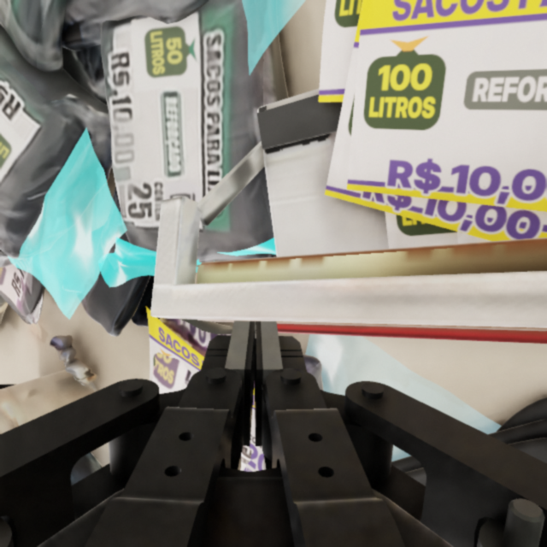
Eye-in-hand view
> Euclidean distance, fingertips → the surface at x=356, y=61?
150mm
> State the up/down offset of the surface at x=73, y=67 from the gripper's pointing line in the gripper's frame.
up by 123mm
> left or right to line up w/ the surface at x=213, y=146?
left
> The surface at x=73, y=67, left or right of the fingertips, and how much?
left by 148mm
